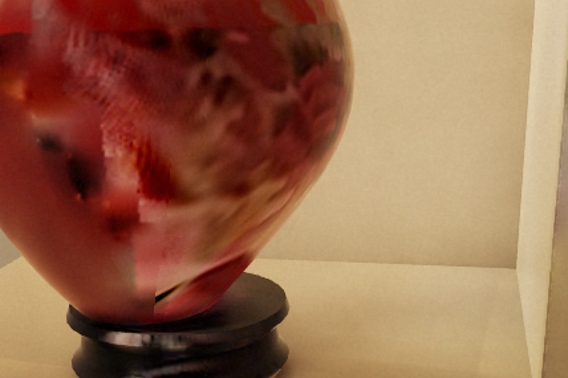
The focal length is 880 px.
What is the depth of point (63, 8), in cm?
38.5
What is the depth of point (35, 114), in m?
0.395
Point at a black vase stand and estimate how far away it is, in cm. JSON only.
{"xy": [162, 354], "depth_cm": 48.0}
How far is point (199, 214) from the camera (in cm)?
42.0
